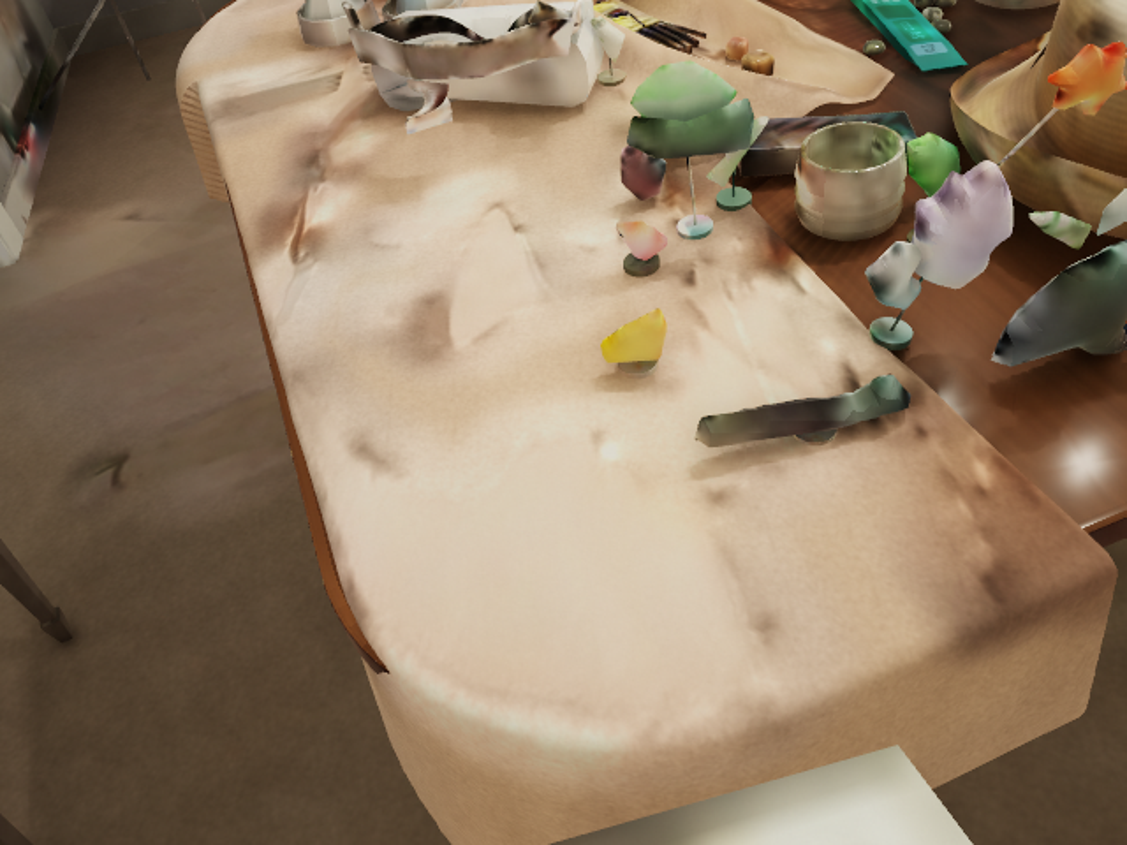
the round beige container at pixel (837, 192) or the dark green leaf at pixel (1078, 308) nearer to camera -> dark green leaf
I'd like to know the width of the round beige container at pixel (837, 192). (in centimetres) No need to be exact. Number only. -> 6
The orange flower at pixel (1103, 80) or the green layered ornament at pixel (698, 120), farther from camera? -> green layered ornament
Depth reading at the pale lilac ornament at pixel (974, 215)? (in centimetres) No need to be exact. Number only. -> 50
